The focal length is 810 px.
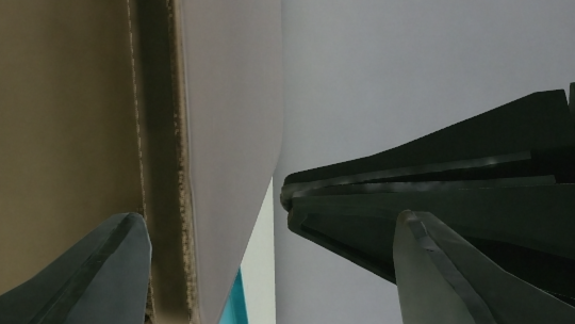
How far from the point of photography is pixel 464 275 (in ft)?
0.371

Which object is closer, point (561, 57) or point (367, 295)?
point (561, 57)

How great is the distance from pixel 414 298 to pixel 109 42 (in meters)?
0.097

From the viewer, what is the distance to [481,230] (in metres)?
0.195

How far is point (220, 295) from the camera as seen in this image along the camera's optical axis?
243 mm

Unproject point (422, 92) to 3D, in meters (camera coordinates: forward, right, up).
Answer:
(0.818, 0.136, 0.070)

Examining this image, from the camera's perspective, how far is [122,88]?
19.3cm

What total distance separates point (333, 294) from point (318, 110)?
21.4 cm

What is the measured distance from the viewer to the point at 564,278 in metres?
0.205

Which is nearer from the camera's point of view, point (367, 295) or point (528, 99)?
point (528, 99)

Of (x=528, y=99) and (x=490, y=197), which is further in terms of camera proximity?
(x=528, y=99)

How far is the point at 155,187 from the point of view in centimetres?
20.1

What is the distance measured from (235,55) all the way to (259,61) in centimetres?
4.9

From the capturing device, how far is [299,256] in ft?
2.933

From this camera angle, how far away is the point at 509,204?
0.648 feet

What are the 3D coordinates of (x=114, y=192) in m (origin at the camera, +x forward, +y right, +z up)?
(0.204, -0.044, -0.008)

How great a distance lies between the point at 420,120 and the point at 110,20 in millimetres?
664
